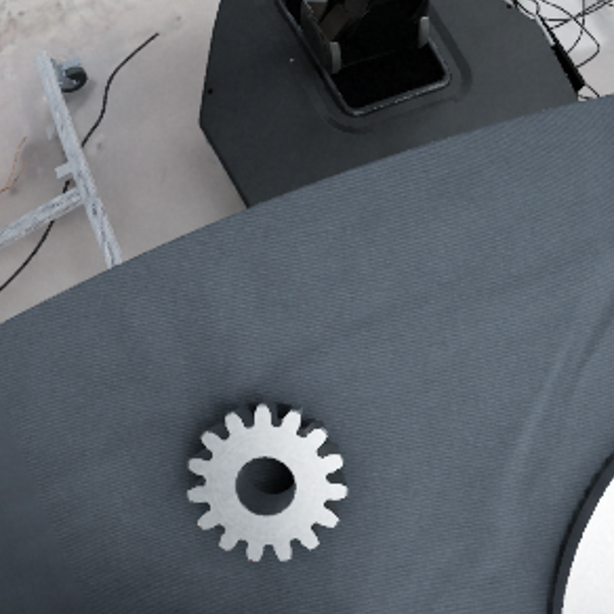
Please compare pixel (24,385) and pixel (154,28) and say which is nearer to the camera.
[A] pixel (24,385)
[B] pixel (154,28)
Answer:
A
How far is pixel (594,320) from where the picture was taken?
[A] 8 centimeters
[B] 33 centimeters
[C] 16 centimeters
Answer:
C
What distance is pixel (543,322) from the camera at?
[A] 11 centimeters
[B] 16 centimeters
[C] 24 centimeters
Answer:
B
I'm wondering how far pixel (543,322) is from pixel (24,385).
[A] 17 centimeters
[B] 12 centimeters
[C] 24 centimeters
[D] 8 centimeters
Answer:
A
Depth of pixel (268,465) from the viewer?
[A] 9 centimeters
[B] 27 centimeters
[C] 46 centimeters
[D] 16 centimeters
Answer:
D
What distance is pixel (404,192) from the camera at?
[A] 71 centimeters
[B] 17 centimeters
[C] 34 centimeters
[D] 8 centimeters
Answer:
B
